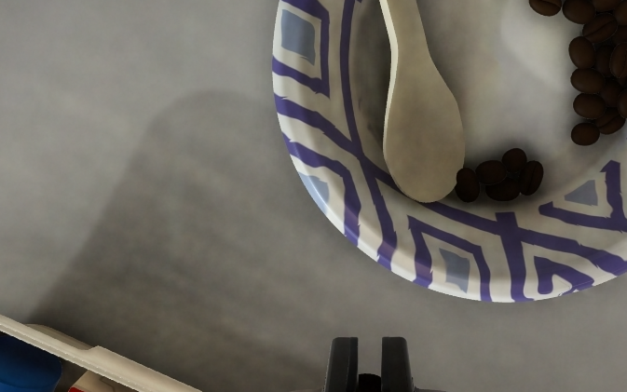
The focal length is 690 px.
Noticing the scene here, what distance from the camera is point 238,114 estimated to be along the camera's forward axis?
0.815 feet

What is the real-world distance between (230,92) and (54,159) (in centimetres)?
6.9

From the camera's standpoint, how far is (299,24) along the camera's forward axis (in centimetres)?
20.5

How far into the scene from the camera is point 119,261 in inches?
10.35

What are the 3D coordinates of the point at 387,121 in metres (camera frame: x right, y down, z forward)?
(0.023, -0.024, 0.217)

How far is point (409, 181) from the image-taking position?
23.4 centimetres

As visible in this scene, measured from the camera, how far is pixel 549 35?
0.767ft

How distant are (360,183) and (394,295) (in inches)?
2.28

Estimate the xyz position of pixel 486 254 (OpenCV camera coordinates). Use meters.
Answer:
(0.057, 0.019, 0.223)

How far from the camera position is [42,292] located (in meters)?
0.268

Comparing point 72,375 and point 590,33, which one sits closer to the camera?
point 590,33

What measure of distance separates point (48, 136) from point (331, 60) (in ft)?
0.354

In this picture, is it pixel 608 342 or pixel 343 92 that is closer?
pixel 343 92

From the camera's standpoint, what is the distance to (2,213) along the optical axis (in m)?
0.262

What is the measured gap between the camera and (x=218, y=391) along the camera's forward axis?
0.271 m

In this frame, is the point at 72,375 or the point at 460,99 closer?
the point at 460,99

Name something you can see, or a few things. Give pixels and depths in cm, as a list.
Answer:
- white spoon (422, 141): 23.8 cm
